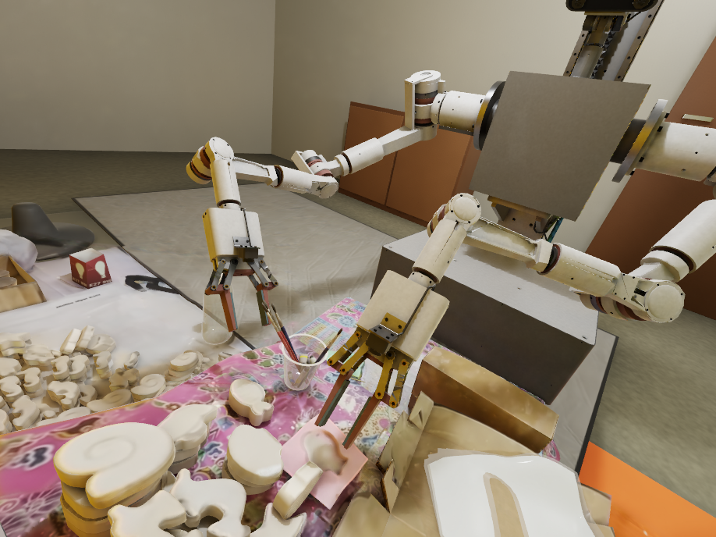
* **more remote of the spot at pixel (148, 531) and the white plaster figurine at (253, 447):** The white plaster figurine at (253, 447).
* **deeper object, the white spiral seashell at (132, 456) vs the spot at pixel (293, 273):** The spot at pixel (293, 273).
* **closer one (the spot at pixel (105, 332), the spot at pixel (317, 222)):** The spot at pixel (105, 332).
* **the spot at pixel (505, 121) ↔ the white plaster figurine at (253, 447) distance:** 84 centimeters.
